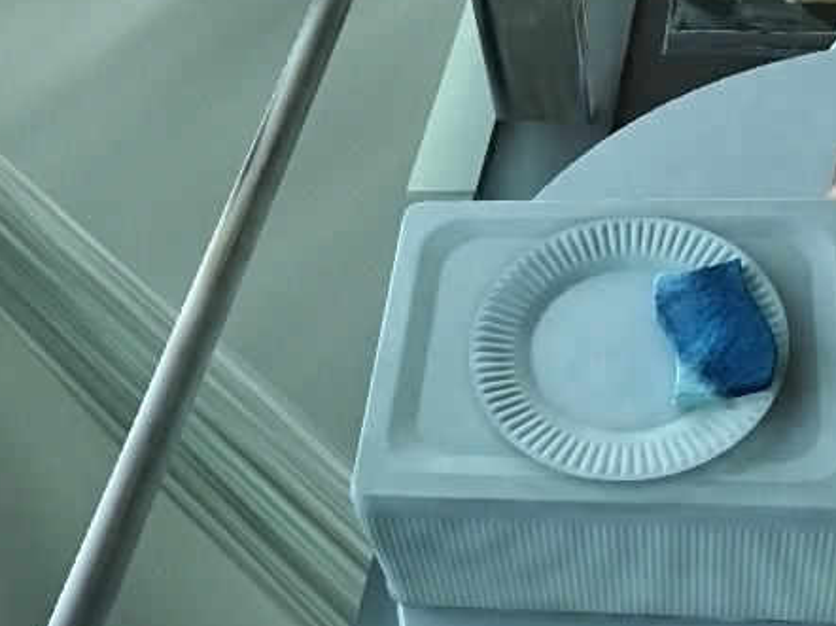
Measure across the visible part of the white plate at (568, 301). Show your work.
Actual size ≈ 22.4 cm
Opposite edges: (469, 348), (788, 348)
Apparent size = 788 - 469 = 319 px
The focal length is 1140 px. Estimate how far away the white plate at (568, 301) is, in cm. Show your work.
Distance from the camera = focal length · actual size / apparent size = 1140 · 22.4 / 319 = 80.1 cm
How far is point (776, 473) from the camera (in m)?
0.744
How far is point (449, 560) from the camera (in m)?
0.823
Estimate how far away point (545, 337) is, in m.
0.829
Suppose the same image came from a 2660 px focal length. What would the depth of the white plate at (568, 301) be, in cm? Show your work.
Distance from the camera = focal length · actual size / apparent size = 2660 · 22.4 / 319 = 186.8 cm
